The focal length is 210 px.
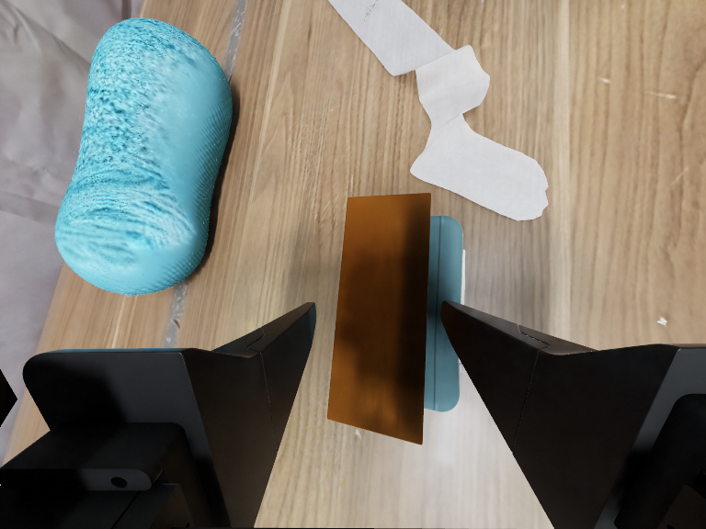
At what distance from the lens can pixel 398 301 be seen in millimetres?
92

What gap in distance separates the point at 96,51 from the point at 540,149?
1.228 feet

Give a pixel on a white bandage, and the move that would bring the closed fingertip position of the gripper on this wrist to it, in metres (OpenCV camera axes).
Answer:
[520, 185], offset (0.111, -0.082, 0.048)

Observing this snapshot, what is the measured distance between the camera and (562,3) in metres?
0.172

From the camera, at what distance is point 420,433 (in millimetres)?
82

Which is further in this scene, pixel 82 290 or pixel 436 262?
pixel 82 290

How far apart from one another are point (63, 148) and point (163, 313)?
32.8cm

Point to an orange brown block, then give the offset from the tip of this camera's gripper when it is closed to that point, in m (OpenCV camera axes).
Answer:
(393, 358), offset (0.004, 0.015, -0.020)

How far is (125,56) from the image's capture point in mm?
178

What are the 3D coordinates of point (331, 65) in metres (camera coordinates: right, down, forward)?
(-0.024, -0.219, 0.233)

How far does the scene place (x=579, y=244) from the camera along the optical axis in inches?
5.65

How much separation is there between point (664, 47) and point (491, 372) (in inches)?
10.34

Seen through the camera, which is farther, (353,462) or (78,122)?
(78,122)

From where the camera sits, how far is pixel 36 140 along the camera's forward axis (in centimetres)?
29.9

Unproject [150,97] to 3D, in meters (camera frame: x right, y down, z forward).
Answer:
(-0.175, -0.144, 0.184)

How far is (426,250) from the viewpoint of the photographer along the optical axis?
9.2 cm

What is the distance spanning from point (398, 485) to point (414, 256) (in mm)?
173

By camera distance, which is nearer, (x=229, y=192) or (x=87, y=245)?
(x=87, y=245)

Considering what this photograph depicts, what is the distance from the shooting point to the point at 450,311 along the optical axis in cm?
9.6
